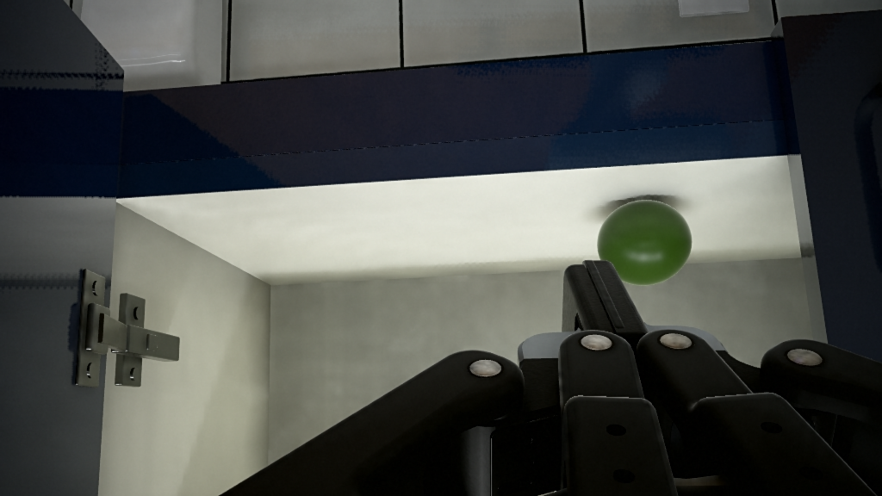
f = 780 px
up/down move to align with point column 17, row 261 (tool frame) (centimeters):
down by 6.0
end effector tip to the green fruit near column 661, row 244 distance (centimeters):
34.7
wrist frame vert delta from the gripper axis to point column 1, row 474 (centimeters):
down by 13.8
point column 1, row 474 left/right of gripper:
left
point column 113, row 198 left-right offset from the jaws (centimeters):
left by 22.8
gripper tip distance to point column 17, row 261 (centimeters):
28.8
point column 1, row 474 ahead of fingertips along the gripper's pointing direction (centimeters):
11.9
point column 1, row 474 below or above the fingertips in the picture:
below
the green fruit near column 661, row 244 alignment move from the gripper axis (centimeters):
right by 10.9 / down by 10.5
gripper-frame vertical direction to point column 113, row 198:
down
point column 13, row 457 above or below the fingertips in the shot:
below
